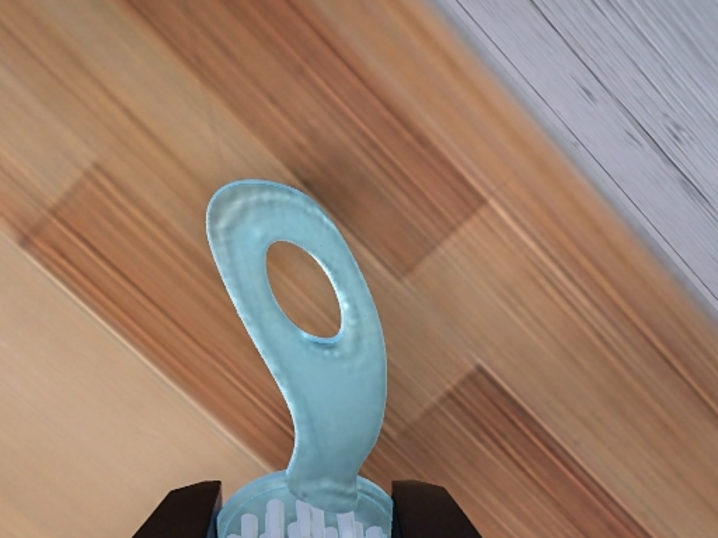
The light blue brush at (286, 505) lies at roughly 0.164 m from the camera.
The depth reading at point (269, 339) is 0.159 m.
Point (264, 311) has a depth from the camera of 0.159 m.
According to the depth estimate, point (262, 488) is 0.161 m from the camera.
